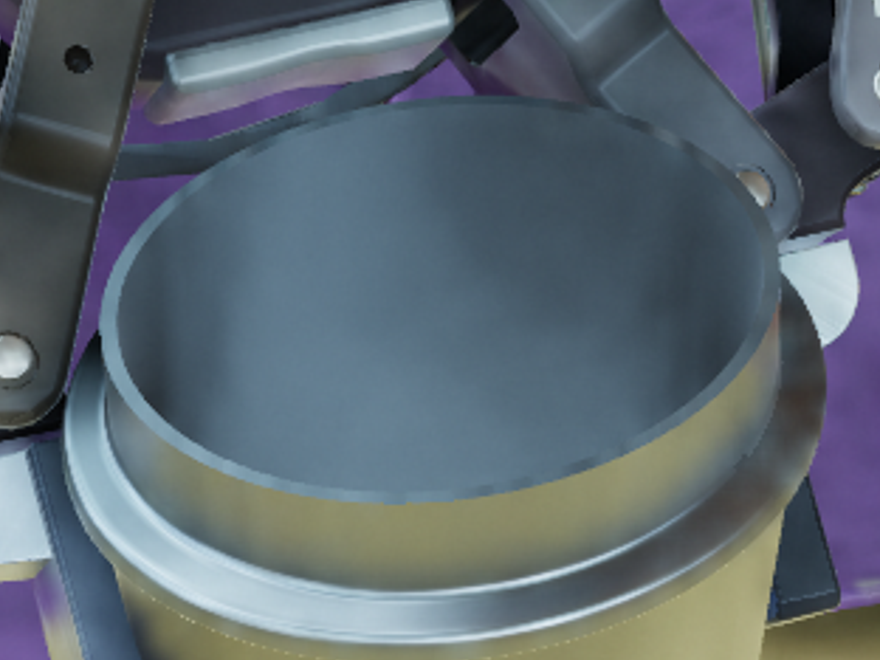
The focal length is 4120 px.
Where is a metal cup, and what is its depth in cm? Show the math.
Pixel: (393, 562)
Endpoints: (141, 656), (820, 439)
Apparent size = √((820 - 141)² + (656 - 439)²) = 713 px
Real size ≈ 6.7 cm
Distance = focal length × real size / apparent size = 4120 × 6.7 / 713 = 38.7 cm
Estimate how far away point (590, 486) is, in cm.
36.8
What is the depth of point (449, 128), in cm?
41.1
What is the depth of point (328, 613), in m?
0.37
